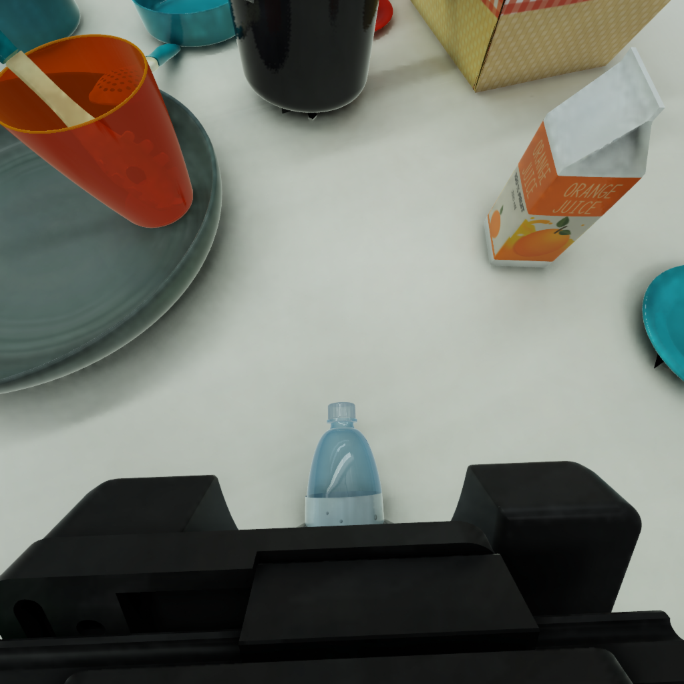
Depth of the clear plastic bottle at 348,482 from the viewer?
5.2 in from the camera.
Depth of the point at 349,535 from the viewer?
1.5 in from the camera.
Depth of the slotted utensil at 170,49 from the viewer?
11.3 in from the camera.
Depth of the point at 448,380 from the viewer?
7.4 in from the camera.
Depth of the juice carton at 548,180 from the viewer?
6.1 in from the camera.
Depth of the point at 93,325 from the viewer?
7.7 in from the camera.
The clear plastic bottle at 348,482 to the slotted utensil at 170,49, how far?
Best guess: 15.9 in.
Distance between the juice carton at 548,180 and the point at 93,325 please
Close to 10.8 in.
